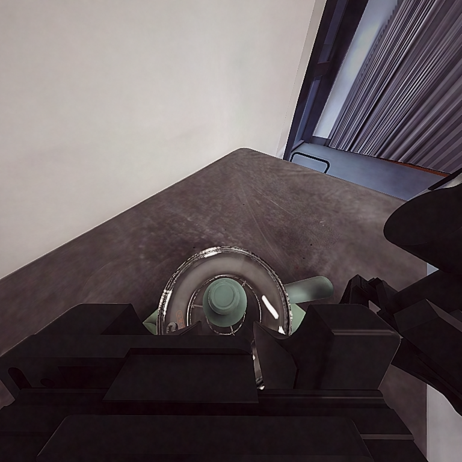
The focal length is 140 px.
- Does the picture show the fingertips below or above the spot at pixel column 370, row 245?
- The fingertips appear below the spot at pixel column 370, row 245 in the picture.
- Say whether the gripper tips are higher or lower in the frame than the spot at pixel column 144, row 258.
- The gripper tips are lower in the frame.
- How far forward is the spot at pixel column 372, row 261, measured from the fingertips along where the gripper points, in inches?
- Around 8.4 in forward.
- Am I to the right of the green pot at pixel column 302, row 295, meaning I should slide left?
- no
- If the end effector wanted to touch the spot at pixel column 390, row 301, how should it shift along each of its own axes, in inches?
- You'd move 7.0 in to the right, 0.5 in up and 0.7 in forward.
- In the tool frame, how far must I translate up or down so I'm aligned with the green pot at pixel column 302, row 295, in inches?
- It's 0.5 in down in the gripper's frame.
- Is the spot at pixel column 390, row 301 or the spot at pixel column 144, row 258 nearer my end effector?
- My pick is the spot at pixel column 390, row 301.
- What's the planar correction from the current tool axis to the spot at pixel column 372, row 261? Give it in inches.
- The in-plane displacement from the gripper axis to the spot at pixel column 372, row 261 amounts to 14.4 in to the right and 1.8 in down.
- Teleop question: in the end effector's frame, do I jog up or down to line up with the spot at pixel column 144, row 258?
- In the tool frame, the vertical direction toward the spot at pixel column 144, row 258 is down.
